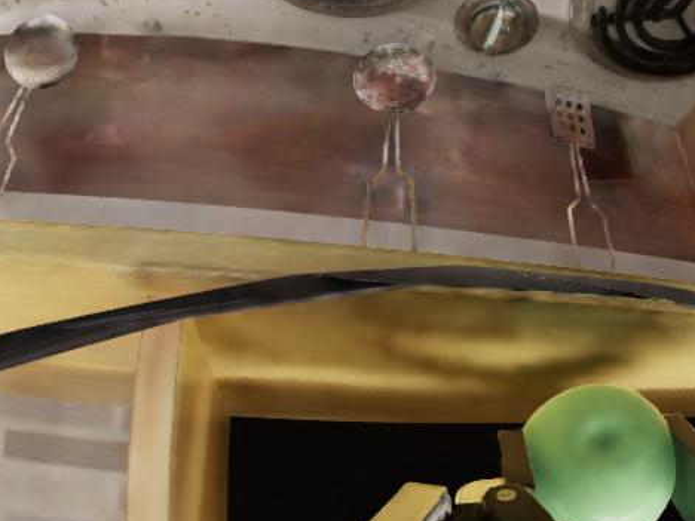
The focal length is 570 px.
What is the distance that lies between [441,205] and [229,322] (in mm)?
213

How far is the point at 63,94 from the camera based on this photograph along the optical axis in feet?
1.063

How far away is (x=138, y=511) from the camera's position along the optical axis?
97mm

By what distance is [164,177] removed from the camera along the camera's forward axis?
0.306 metres

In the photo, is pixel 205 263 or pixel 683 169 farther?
pixel 683 169

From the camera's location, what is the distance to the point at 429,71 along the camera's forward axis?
0.280 metres

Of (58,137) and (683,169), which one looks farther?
(683,169)

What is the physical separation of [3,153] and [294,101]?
0.605 feet

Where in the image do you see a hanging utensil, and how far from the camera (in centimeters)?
(397, 74), 28.4 centimeters

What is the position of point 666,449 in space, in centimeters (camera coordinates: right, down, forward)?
(8.2, 5.0, 12.5)

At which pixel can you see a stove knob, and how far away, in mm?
(504,30), 313 mm

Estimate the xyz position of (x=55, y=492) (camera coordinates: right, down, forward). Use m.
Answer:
(-0.126, 0.090, 0.202)

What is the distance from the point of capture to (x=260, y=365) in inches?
6.32

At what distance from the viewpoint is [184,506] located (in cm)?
11.6

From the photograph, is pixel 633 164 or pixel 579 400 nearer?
pixel 579 400

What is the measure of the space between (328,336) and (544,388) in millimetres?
88

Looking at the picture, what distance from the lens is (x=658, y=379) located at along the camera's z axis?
0.175 m

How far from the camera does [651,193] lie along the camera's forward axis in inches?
13.96

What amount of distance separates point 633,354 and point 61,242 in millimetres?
151
